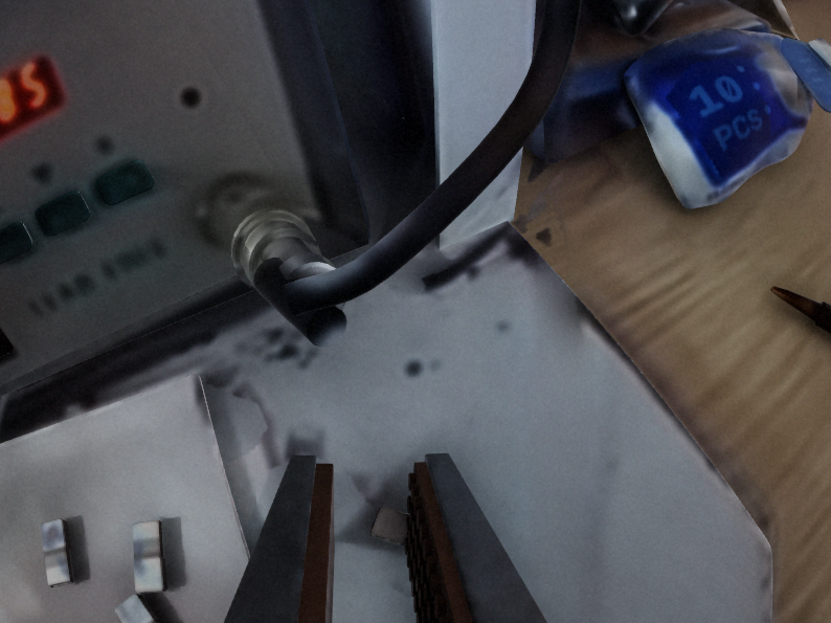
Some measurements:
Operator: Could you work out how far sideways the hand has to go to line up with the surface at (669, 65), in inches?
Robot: Something like 4.3 inches right.
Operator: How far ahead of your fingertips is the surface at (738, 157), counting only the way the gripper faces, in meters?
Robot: 0.072 meters along the approach axis.
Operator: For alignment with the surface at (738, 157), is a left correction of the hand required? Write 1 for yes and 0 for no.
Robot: 0
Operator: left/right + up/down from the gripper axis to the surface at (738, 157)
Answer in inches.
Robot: Shift 5.3 inches right and 3.0 inches up.
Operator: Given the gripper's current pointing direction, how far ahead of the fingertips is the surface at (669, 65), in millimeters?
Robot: Close to 80 millimeters.
